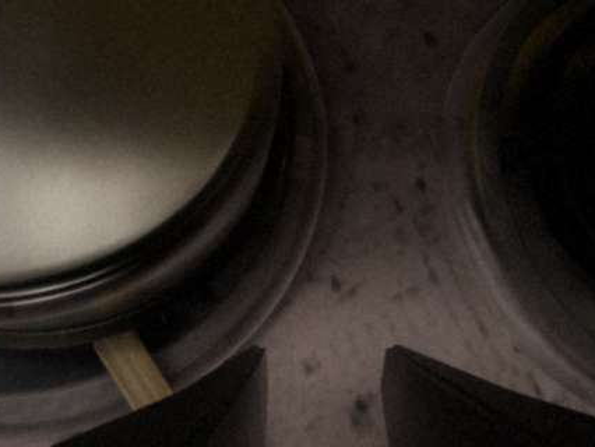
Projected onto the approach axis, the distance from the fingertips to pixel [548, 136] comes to 0.055 meters.
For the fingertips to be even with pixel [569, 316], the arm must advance 0.026 meters.
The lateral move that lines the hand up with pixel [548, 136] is 0.056 meters right.
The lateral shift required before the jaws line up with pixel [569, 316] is 0.059 meters right.
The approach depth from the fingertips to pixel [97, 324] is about 0.008 meters.
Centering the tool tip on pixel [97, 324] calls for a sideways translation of 0.043 meters left.
